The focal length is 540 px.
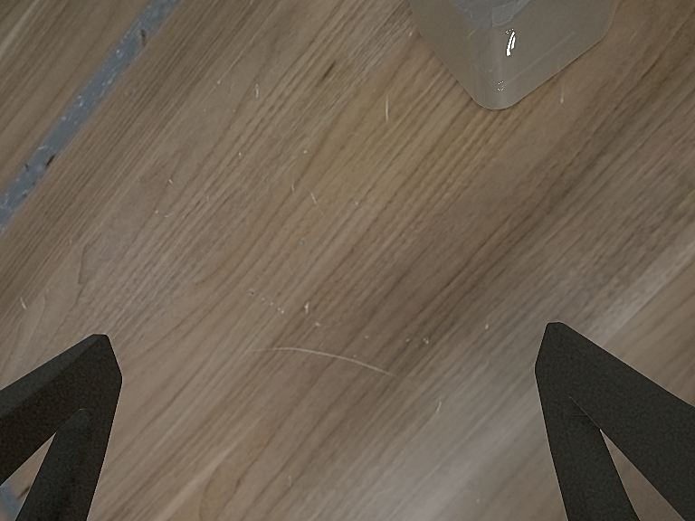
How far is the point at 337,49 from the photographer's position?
1.104 ft

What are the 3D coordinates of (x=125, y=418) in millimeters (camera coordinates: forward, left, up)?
(350, 144, -103)

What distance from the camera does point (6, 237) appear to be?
1.299 ft

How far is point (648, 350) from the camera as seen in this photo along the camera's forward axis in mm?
269

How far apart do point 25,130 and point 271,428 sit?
28.9 cm

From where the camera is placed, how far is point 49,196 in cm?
38.9

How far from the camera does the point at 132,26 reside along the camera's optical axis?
384 millimetres

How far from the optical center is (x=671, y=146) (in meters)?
0.276

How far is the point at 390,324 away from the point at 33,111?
0.313m

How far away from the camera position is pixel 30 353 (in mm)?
378

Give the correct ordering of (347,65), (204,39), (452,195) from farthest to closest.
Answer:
(204,39), (347,65), (452,195)

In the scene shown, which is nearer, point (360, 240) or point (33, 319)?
point (360, 240)

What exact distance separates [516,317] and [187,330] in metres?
0.201

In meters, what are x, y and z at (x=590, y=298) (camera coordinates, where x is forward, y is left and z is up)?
(0.279, -0.126, -0.020)

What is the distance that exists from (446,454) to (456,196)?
14.2 centimetres

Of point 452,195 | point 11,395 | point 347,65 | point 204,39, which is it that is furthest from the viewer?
point 204,39

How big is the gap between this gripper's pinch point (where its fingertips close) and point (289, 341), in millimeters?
215

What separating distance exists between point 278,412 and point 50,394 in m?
0.242

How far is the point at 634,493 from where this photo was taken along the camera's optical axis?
26.4 centimetres

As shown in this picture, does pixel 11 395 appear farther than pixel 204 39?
No

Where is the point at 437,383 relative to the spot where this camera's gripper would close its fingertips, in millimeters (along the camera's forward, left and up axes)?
(183, -54, -49)

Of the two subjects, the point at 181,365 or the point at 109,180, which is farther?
the point at 109,180

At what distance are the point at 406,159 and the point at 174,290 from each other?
0.171m

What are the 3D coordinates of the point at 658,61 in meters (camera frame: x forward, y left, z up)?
(0.283, -0.163, 0.105)

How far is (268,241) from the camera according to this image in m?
0.335

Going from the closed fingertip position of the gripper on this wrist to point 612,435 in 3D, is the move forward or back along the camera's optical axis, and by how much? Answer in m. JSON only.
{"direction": "back", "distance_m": 0.030}

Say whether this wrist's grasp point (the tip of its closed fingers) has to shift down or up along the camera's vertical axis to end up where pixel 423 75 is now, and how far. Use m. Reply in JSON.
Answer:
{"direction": "up", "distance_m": 0.128}
